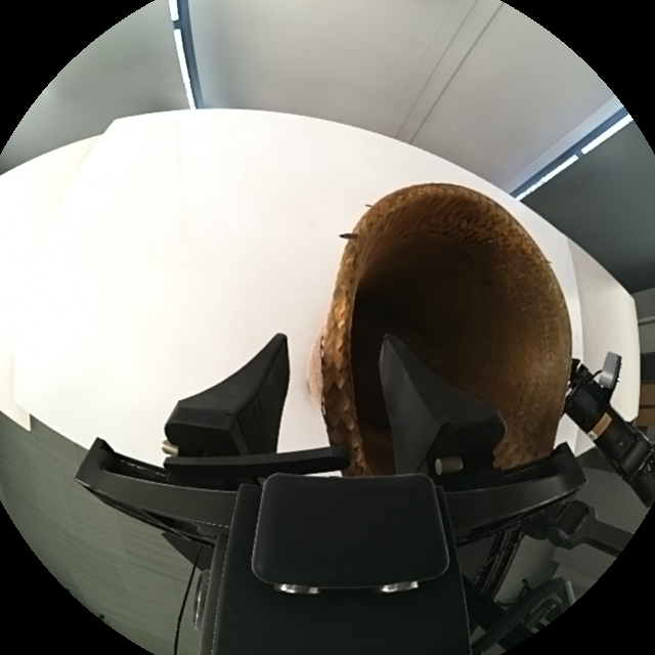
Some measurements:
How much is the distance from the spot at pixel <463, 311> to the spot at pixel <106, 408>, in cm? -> 53.2 cm
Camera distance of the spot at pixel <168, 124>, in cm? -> 37.2 cm
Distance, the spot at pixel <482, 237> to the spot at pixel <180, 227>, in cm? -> 41.7 cm
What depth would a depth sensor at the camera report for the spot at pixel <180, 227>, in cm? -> 34.6 cm
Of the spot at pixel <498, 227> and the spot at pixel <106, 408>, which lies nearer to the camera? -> The spot at pixel <498, 227>
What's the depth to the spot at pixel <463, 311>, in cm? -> 27.8 cm
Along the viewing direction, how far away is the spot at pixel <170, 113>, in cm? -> 37.7 cm
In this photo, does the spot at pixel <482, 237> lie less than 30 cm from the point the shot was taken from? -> Yes
